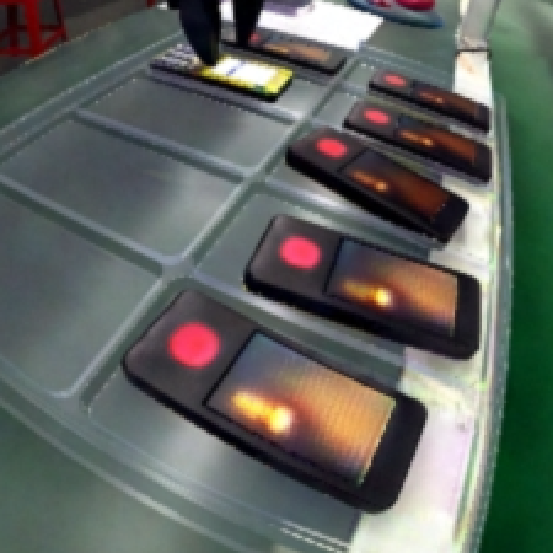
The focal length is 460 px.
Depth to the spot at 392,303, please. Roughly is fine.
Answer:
23 centimeters.
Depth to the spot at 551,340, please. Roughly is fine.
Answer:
25 centimeters.
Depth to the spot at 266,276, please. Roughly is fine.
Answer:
23 centimeters.
